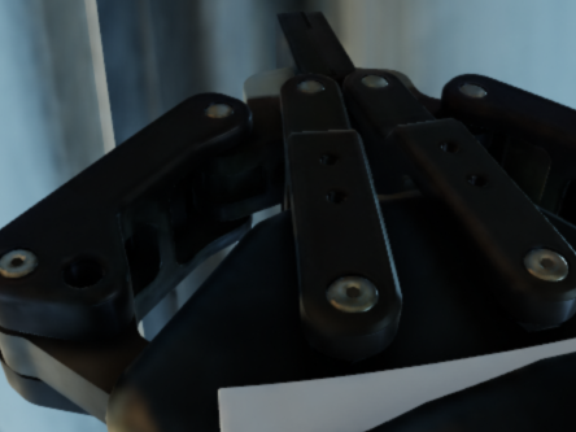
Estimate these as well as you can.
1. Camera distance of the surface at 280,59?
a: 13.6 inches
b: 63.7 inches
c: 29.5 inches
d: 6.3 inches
d
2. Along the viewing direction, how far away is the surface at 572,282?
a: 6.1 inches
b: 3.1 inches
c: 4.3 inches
b
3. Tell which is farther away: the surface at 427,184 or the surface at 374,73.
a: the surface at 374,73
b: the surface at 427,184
a
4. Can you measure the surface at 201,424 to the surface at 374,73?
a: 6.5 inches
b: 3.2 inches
b
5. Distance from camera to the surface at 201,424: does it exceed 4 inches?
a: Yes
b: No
b
